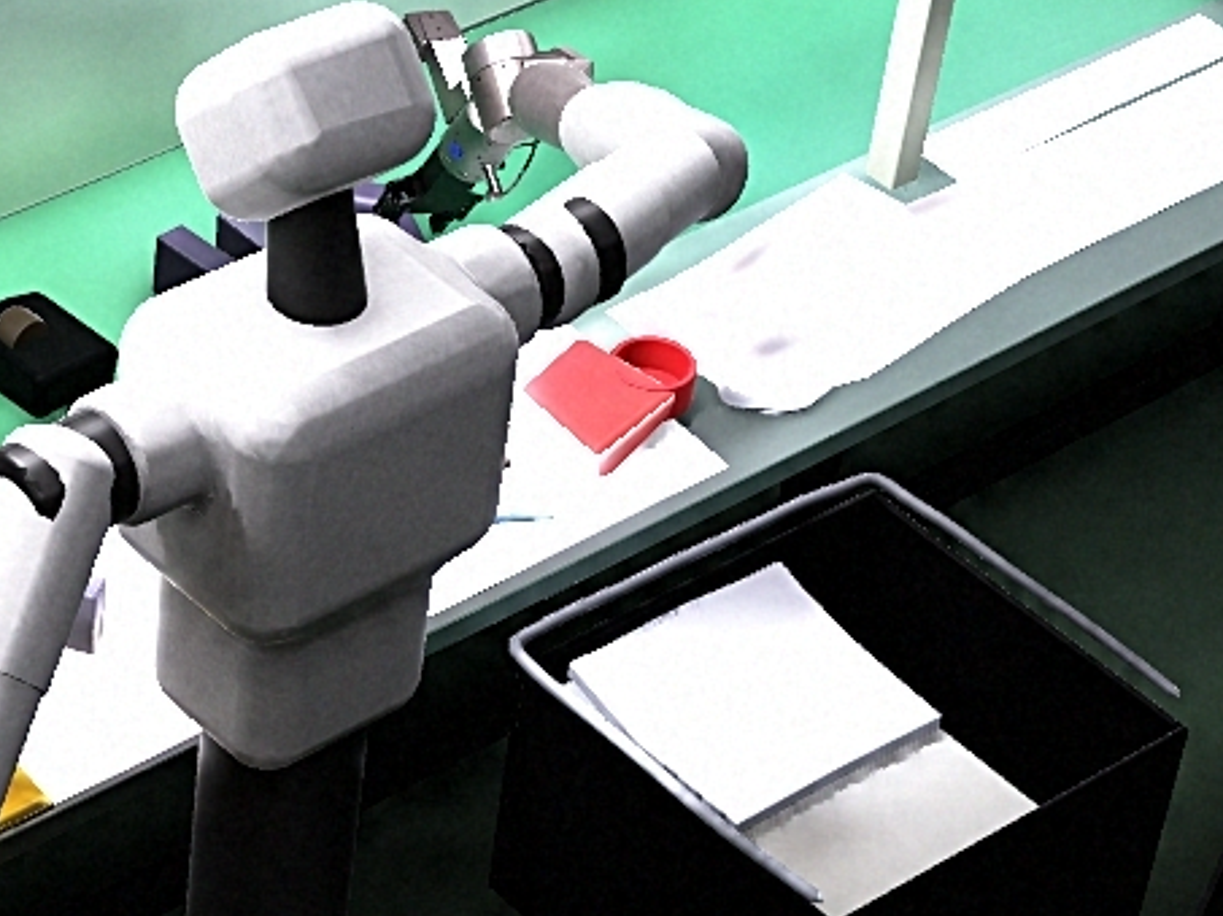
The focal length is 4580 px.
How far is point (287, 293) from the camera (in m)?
3.266
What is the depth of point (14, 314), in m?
3.990
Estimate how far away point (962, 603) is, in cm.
408.7
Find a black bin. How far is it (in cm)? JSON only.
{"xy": [608, 841], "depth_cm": 389.8}
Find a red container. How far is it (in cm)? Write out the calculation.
Pixel: (638, 393)
Endpoints: (564, 350), (643, 440)
Apparent size = √((643 − 564)² + (440 − 350)²) = 120 px
Physical size ≈ 11.1 cm
Distance = focal length × physical size ÷ apparent size = 4580 × 11.1 ÷ 120 = 423.6 cm
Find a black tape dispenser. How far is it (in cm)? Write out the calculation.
Pixel: (28, 358)
Endpoints: (5, 397), (67, 311)
Apparent size = √((67 − 5)² + (397 − 311)²) = 106 px
Physical size ≈ 9.9 cm
Distance = focal length × physical size ÷ apparent size = 4580 × 9.9 ÷ 106 = 427.8 cm
